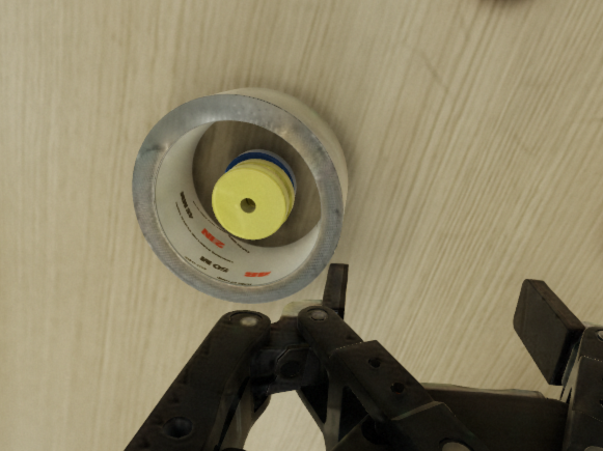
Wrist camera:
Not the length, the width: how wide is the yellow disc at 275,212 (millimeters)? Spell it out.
thirty-six millimetres

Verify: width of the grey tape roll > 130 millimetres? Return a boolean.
false

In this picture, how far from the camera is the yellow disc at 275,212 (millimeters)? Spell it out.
two hundred seven millimetres

